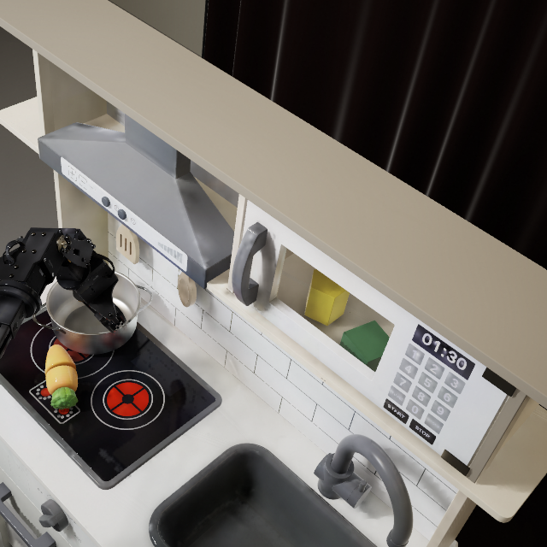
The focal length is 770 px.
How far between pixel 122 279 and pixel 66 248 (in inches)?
9.73

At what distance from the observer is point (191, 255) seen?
0.756 m

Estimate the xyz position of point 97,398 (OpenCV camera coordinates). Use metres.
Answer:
(-0.219, 0.156, 0.958)

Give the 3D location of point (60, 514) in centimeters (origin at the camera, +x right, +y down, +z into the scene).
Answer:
(-24.9, 28.2, 90.0)

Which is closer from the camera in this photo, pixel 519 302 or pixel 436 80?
pixel 519 302

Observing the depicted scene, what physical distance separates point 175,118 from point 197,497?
0.446 meters

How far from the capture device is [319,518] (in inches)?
35.36

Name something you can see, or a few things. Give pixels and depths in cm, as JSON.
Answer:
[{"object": "toy carrot", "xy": [53, 360], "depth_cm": 94.7}, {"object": "wooden spoon", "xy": [185, 285], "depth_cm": 96.0}, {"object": "oven knob", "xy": [51, 518], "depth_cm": 89.4}, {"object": "wooden slotted spatula", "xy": [123, 244], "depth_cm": 101.3}, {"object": "faucet", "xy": [346, 483], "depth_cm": 87.7}, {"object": "tap spout", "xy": [390, 477], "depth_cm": 77.6}]

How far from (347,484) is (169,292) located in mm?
347

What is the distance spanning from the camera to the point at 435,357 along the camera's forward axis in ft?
1.967

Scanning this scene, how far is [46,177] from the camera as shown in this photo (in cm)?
212.0

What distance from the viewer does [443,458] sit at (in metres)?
0.646

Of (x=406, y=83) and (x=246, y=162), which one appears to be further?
(x=406, y=83)

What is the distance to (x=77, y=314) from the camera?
1.049 metres

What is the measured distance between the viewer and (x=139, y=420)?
3.097 ft

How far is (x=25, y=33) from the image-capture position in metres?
0.794

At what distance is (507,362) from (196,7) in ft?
7.547

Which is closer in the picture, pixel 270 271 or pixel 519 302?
pixel 519 302
